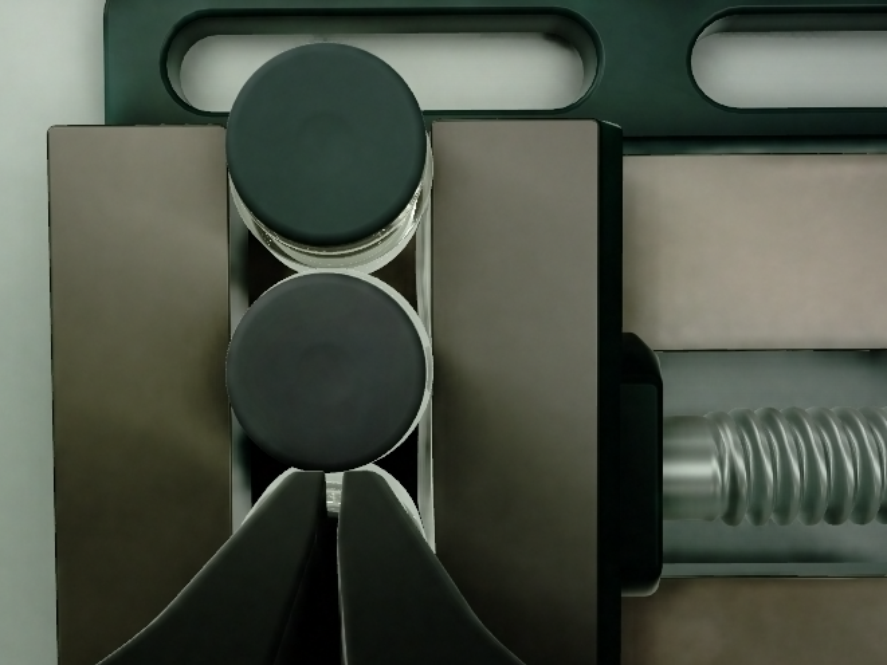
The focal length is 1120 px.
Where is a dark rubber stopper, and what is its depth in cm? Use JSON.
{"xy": [303, 388], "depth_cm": 10.4}
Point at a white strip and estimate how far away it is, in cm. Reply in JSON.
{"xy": [426, 463], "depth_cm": 11.9}
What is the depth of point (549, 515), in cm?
12.0
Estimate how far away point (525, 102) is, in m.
0.162
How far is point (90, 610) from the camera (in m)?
0.121
